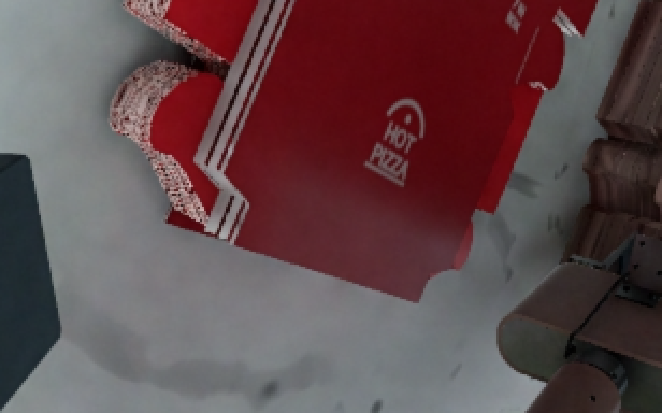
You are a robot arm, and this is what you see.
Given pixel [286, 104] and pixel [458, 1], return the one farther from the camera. Pixel [458, 1].
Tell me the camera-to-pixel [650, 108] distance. 59.2 centimeters.
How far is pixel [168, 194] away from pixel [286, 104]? 6.9 centimeters.
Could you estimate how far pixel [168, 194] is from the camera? 33.3 centimeters.
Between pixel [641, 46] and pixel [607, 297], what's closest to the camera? Pixel [607, 297].
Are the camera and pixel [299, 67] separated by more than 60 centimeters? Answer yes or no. No.
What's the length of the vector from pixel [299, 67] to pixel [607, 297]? 27.8 centimeters.
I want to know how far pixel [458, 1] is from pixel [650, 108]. 30.5 centimeters.
